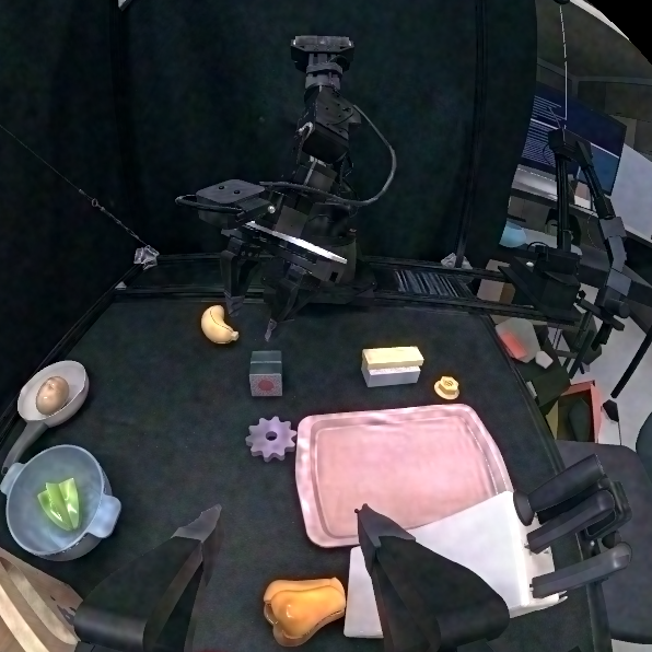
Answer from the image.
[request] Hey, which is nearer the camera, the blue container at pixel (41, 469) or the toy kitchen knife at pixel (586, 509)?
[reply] The toy kitchen knife.
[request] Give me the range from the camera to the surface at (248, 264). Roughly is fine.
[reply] 38 cm.
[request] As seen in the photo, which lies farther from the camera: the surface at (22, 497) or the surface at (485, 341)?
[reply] The surface at (485, 341).
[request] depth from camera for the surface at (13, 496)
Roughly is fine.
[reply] 17 cm.
